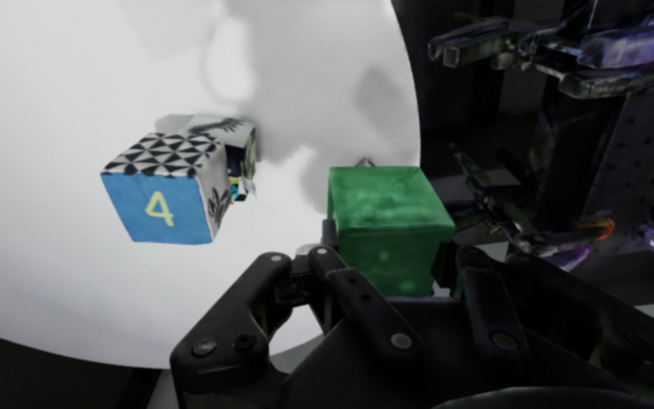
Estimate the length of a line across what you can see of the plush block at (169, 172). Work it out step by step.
Real span ≈ 10.6 cm
Opposite edges: (166, 243), (172, 133)
Apparent span = √((172 - 166)² + (243 - 133)²) = 110 px
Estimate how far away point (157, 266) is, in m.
0.522
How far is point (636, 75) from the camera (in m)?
0.225
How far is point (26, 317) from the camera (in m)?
0.601
